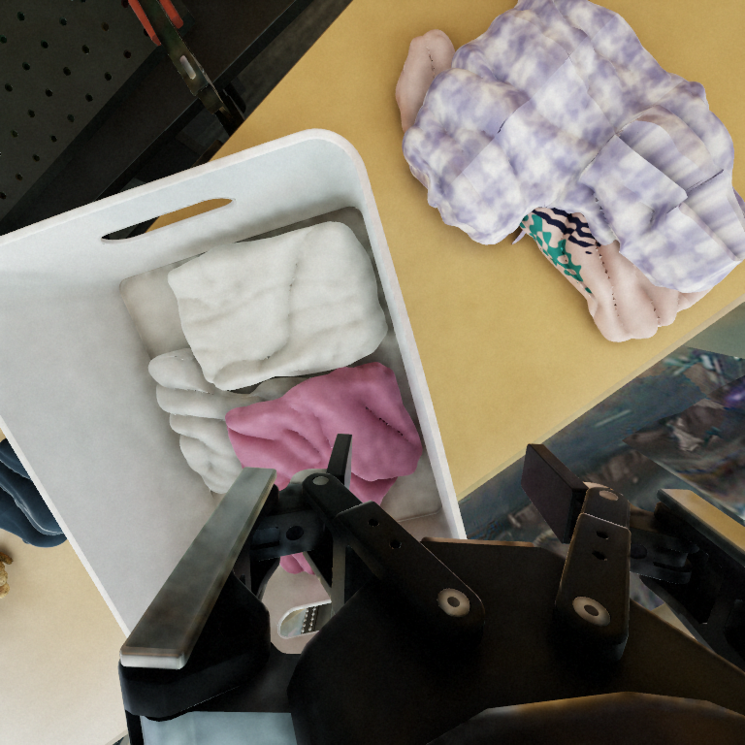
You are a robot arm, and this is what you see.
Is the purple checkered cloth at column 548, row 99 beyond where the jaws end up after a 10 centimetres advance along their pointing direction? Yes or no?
yes

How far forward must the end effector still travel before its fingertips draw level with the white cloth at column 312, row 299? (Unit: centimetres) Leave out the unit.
15.1

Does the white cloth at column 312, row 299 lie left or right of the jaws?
left

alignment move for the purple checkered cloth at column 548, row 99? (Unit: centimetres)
10.0 to the right, 21.3 up

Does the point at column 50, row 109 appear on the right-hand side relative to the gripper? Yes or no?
no

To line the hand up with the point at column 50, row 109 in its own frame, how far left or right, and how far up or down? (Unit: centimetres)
32.0 to the left, 22.9 up

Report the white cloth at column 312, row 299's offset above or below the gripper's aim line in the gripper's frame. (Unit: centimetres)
6.5 up

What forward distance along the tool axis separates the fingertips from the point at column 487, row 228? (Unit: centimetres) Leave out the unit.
16.6

